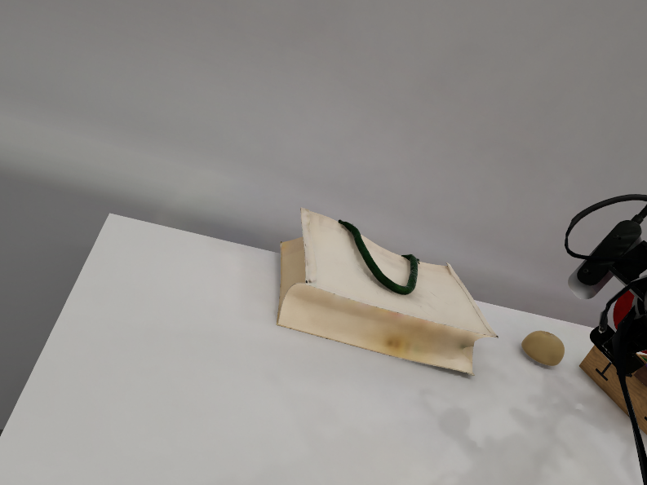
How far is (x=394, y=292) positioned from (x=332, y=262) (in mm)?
108

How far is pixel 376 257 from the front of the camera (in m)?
0.871

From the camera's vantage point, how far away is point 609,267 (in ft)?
1.671

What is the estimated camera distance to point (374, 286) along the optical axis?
767mm

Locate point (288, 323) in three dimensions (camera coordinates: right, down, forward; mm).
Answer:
(-51, 116, 723)

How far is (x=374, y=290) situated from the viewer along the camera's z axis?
75.3cm

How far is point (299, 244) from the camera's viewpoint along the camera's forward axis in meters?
0.887

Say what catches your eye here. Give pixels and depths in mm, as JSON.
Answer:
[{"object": "white bag", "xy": [357, 306], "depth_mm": 746}, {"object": "round beige ball", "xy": [554, 348], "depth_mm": 871}]

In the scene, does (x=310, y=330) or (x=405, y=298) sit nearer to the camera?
(x=310, y=330)

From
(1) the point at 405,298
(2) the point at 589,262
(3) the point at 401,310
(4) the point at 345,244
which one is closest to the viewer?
(2) the point at 589,262

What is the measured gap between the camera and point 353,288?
72.8cm

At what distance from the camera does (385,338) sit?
2.500ft

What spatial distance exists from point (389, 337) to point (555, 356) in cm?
32.2

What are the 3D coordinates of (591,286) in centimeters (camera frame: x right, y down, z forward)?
(27.6, 4.5, 52.3)

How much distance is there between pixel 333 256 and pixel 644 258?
1.359ft

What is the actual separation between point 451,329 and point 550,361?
229 millimetres

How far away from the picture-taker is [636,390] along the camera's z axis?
2.741 feet

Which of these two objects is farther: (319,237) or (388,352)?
(319,237)
